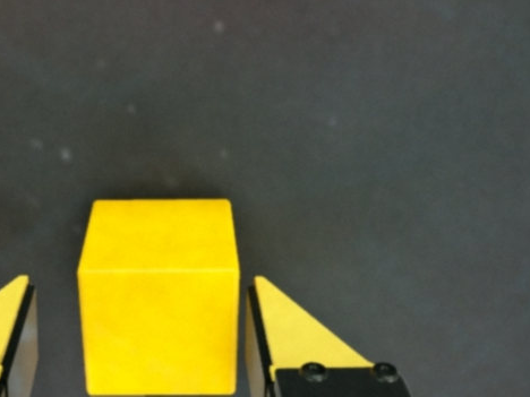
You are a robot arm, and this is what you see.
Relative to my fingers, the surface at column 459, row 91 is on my right.
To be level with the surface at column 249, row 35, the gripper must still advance 2.1 cm.
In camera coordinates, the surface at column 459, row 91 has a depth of 15.3 cm.
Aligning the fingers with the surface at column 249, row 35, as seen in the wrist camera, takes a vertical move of 5.4 cm up.
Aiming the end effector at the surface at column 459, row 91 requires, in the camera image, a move up.
